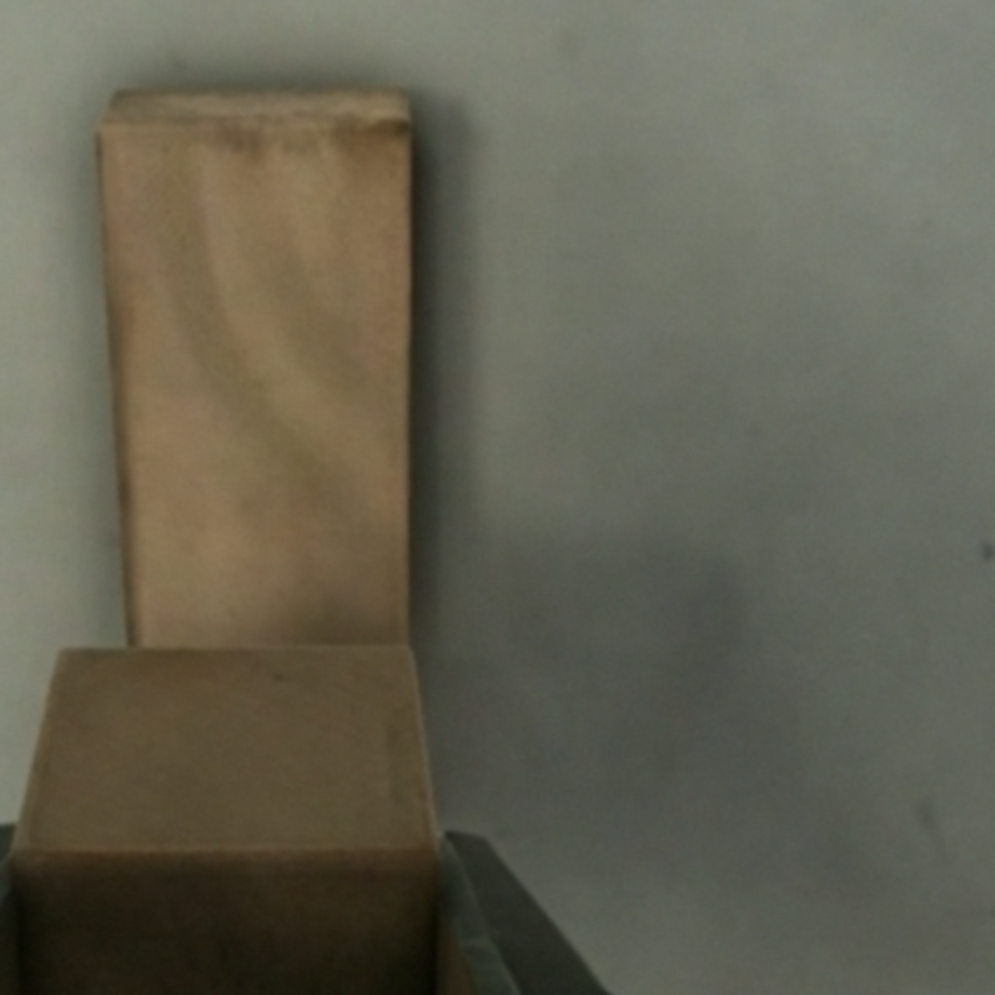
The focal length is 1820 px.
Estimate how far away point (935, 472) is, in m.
0.20
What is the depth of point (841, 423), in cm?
20.0
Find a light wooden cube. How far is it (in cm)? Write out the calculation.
Pixel: (254, 860)
Endpoints: (16, 915), (438, 915)
Size in pixels = 438 − 16 = 422 px
Physical size ≈ 3.0 cm
Distance from the camera = focal length × physical size / size in pixels = 1820 × 3.0 / 422 = 12.9 cm
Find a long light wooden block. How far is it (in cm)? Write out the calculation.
Pixel: (210, 259)
Endpoints: (110, 369), (407, 365)
Size in pixels = √((407 − 110)² + (369 − 365)²) = 297 px
Physical size ≈ 3.0 cm
Distance from the camera = focal length × physical size / size in pixels = 1820 × 3.0 / 297 = 18.4 cm
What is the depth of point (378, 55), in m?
0.18
